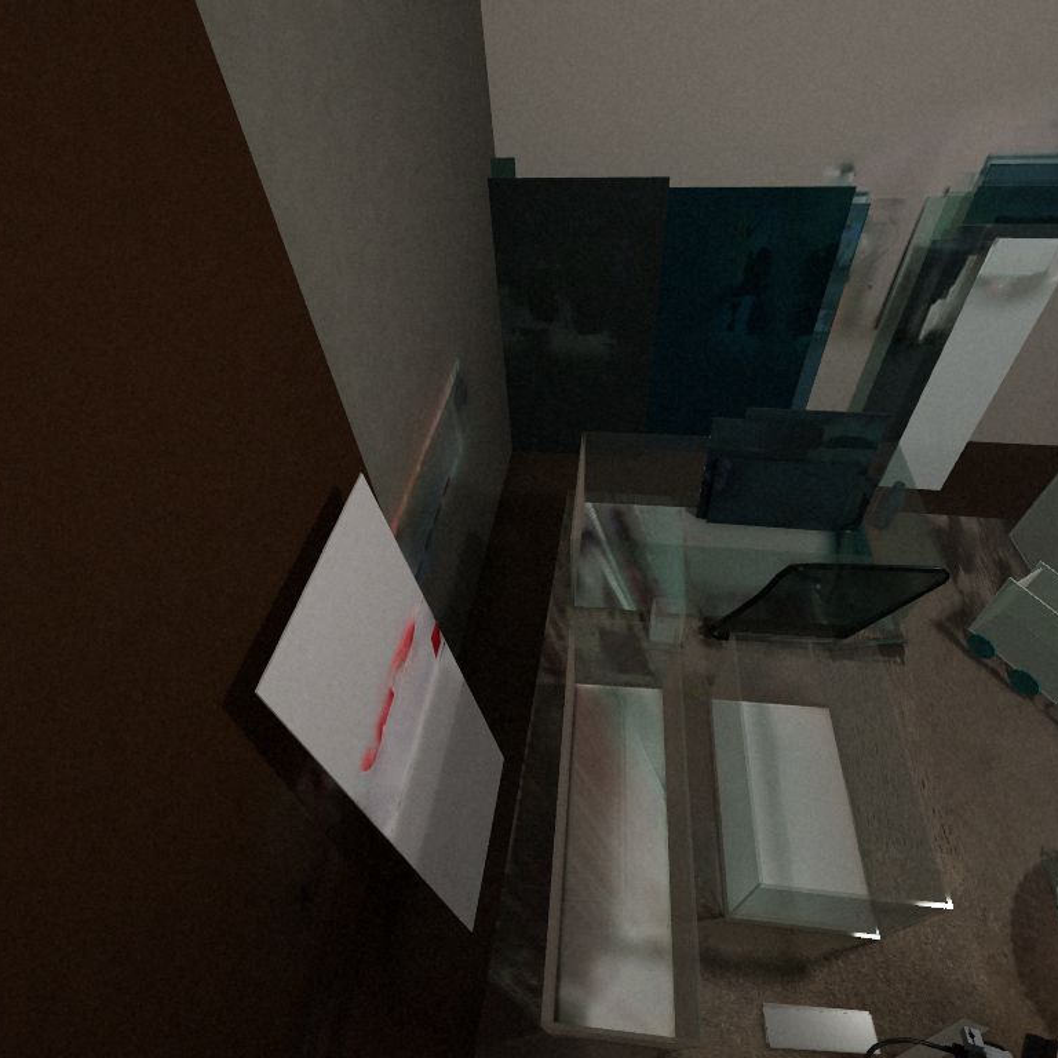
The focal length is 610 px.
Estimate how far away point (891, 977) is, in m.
0.90
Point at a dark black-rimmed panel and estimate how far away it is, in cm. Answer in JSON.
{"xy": [812, 598], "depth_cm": 118.1}
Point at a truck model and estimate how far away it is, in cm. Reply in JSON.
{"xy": [1039, 638], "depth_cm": 109.6}
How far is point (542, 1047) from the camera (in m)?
0.87
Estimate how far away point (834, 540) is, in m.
1.43
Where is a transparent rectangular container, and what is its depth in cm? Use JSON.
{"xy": [781, 792], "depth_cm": 107.0}
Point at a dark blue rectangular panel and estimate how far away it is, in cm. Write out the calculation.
Pixel: (781, 447)
Endpoints: (705, 461), (867, 473)
Size in the image = sqrt((867 - 705)**2 + (473 - 461)**2) = 162 px
Real size ~ 35.3 cm
Depth = focal length * real size / size in the image = 610 * 35.3 / 162 = 132.9 cm
